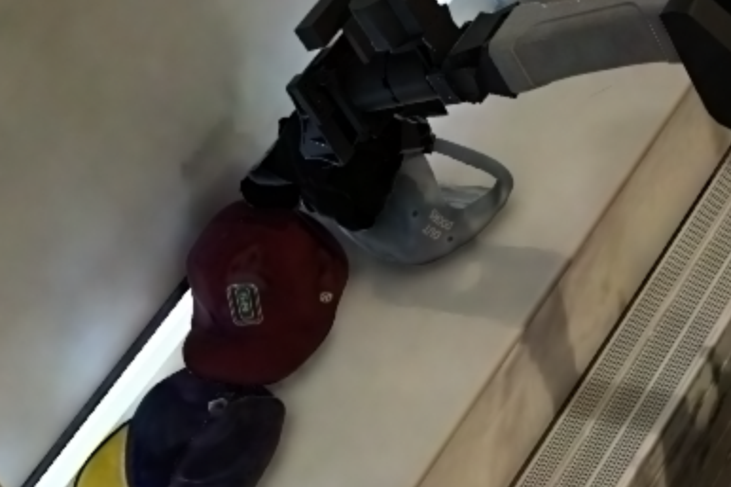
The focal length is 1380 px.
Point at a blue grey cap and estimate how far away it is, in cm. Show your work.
Location: (411, 234)
Edges: (382, 259), (481, 152)
Size in pixels = √((481 - 382)² + (259 - 152)²) = 146 px
Physical size ≈ 16.0 cm
Distance from the camera = focal length · physical size / size in pixels = 1380 · 16.0 / 146 = 151.2 cm
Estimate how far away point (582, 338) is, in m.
1.580
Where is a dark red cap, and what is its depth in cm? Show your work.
Location: (243, 324)
Edges: (189, 283), (336, 311)
Size in pixels = √((336 - 189)² + (311 - 283)²) = 150 px
Physical size ≈ 17.0 cm
Distance from the camera = focal length · physical size / size in pixels = 1380 · 17.0 / 150 = 156.4 cm
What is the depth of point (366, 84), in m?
1.331
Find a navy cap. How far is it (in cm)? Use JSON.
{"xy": [211, 463], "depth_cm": 143.8}
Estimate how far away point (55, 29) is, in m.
1.397
